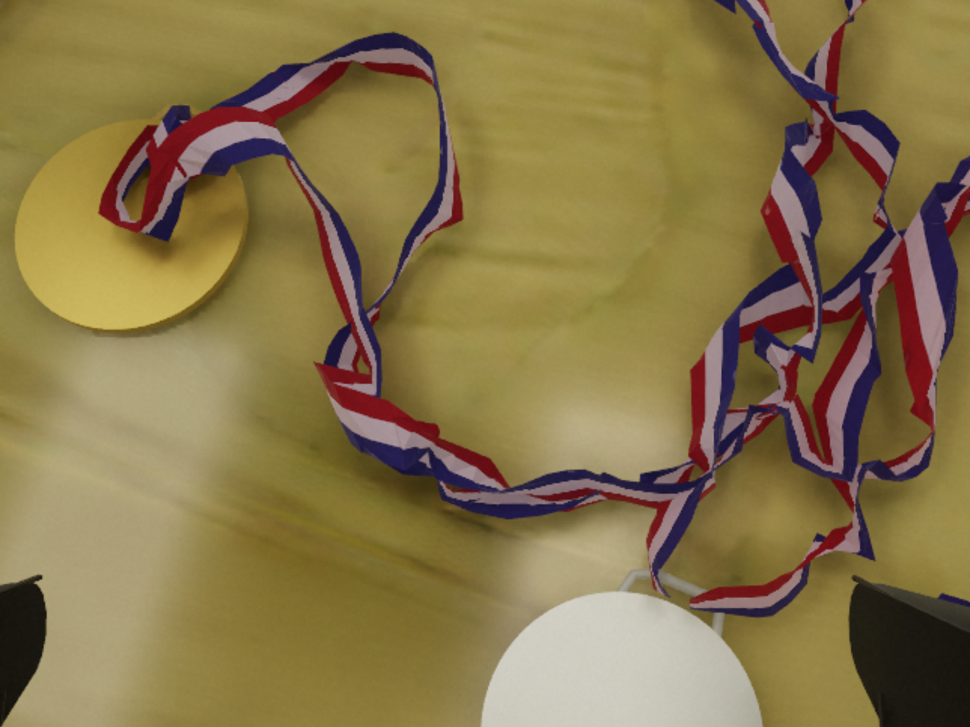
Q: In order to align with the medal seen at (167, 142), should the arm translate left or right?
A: left
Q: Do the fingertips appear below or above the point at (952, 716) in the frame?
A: above
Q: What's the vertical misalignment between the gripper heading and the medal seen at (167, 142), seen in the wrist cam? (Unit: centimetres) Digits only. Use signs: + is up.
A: +4.2
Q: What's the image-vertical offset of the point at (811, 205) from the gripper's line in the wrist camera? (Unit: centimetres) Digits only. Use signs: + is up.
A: +3.3
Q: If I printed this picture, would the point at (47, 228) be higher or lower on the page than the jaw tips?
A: higher
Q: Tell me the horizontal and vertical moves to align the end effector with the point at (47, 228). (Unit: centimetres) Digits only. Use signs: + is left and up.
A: (+7.0, +2.8)
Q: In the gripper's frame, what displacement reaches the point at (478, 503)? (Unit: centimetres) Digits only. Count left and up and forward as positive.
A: (-0.2, -1.1, +6.5)
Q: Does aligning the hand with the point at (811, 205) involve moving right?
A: yep
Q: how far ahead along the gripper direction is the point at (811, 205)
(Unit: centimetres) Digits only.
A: 6.3
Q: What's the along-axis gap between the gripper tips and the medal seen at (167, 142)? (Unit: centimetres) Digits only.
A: 7.8
